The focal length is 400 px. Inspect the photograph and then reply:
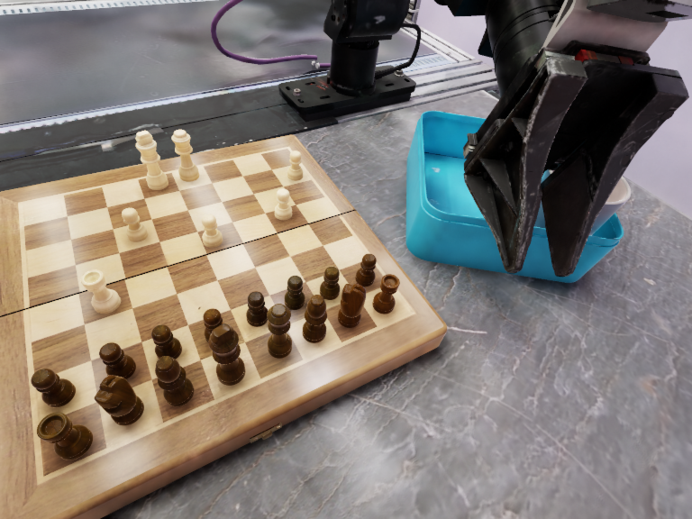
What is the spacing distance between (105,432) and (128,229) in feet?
0.52

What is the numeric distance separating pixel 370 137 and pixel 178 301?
13.18 inches

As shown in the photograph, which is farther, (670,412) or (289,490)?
(670,412)

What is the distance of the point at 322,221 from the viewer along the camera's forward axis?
1.194 feet

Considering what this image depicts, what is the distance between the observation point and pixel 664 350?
1.128 feet

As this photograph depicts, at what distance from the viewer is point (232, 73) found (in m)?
0.58

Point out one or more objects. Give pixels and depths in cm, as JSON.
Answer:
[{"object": "dark brown chess knight", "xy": [350, 310], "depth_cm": 27.8}, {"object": "dark brown pawn", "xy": [164, 336], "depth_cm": 24.4}]

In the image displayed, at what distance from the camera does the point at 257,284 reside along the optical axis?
0.31 metres

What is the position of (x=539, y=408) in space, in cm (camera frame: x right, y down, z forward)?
(14.5, 11.2, 29.6)

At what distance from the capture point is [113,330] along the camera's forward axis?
0.27 metres

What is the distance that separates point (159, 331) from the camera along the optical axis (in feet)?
0.81

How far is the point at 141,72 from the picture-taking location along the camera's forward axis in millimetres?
554

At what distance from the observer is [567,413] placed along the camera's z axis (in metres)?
0.30

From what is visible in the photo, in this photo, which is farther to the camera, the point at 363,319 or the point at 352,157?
the point at 352,157

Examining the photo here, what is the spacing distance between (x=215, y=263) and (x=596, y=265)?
37.3 centimetres

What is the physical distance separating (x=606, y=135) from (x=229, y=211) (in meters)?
0.29

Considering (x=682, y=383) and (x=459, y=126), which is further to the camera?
(x=459, y=126)

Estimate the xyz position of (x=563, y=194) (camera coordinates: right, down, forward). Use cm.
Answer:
(14.9, -4.5, 27.1)
